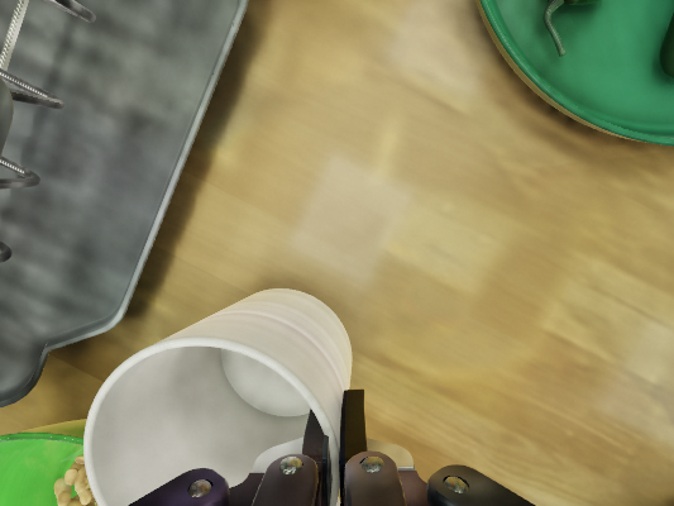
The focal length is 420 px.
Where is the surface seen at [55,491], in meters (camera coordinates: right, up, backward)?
(-0.145, -0.123, -0.220)

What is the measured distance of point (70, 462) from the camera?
22.6cm

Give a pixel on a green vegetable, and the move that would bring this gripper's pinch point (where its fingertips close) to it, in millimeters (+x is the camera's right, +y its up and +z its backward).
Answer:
(559,46), offset (90, 139, -27)

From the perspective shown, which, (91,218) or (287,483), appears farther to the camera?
(91,218)

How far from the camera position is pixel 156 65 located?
182 mm

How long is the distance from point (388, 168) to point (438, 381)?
108 mm

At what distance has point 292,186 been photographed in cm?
20.5

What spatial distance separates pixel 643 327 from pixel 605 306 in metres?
0.02

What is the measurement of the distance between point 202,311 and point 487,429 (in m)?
0.16

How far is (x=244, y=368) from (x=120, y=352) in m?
0.08

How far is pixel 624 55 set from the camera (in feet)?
0.58

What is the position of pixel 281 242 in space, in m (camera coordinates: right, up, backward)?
(-0.028, 0.005, -0.209)

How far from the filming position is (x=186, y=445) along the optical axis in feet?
0.52

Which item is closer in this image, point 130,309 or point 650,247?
point 650,247

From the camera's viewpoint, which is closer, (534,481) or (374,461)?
(374,461)

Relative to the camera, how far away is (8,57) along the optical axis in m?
0.16

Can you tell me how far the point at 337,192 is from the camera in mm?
203

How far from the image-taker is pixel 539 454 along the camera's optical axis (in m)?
0.21
